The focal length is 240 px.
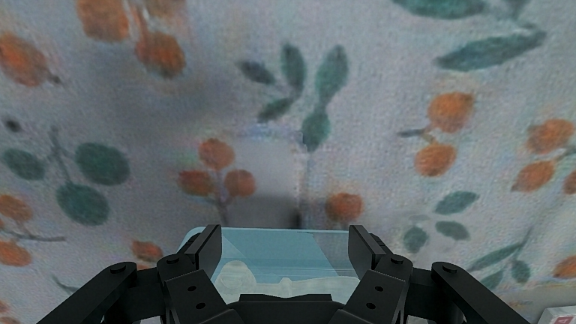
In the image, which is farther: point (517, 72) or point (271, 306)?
point (517, 72)

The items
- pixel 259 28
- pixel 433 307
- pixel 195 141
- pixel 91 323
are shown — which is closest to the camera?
pixel 91 323

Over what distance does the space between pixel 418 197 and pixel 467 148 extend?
0.041m

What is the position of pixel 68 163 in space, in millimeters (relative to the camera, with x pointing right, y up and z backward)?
(-138, -1, -148)

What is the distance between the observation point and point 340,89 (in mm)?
126

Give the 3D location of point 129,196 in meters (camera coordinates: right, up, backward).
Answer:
(-0.107, -0.023, -0.159)

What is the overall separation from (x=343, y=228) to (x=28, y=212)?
8.81 inches

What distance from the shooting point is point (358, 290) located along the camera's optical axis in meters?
0.072

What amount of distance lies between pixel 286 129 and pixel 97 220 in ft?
0.501

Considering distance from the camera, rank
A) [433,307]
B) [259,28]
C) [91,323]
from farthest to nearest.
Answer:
[259,28], [433,307], [91,323]

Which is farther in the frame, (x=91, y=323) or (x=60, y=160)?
(x=60, y=160)

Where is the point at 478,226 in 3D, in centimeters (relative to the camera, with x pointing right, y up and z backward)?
(13.3, -4.6, -16.5)

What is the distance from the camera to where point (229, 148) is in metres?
0.142

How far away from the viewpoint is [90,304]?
7.3 centimetres

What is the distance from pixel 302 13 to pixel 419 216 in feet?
0.477

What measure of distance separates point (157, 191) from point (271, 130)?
3.49 inches

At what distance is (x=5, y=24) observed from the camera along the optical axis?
11.5cm

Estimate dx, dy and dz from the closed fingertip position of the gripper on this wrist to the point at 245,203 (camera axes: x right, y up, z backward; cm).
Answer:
(-2.7, 1.9, -1.3)

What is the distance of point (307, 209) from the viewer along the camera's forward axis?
161mm

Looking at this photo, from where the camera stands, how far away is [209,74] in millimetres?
124

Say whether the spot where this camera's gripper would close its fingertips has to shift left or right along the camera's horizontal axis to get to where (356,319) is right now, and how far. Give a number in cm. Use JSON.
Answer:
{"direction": "right", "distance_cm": 1.9}

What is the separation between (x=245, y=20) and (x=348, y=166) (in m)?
0.097

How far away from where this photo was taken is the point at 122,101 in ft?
0.429

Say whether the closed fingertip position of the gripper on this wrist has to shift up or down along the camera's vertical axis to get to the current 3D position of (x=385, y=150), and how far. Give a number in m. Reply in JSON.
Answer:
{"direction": "up", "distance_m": 0.054}

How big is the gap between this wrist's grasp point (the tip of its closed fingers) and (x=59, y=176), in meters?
0.151

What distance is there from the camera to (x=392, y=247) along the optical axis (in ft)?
0.574

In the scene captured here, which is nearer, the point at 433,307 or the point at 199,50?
the point at 433,307
